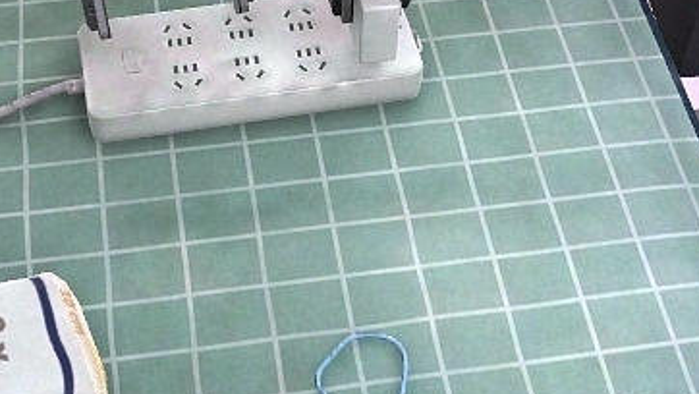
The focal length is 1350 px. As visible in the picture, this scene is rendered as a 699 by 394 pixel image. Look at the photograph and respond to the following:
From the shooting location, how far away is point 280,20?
92.4 centimetres

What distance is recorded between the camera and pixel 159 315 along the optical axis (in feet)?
2.647

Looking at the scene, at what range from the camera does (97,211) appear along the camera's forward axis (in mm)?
854

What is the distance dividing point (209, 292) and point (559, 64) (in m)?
0.305

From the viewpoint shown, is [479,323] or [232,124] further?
[232,124]

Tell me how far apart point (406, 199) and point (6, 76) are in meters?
0.290

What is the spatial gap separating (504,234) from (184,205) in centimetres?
20.4

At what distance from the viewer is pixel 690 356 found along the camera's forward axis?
801 mm

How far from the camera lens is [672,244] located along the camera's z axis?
2.795ft

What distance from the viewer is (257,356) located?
79.2cm

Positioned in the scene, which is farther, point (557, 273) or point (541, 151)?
point (541, 151)

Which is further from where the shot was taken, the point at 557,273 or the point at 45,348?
the point at 557,273

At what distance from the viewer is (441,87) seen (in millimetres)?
929

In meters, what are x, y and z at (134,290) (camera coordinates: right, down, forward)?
(-0.130, 0.057, 0.817)

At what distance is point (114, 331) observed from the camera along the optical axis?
0.799 meters

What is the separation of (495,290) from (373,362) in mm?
91

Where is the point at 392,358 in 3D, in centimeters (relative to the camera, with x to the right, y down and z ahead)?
(2.5, 9.4, 79.4)

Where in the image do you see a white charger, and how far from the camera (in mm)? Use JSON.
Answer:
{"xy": [373, 47], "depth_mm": 866}
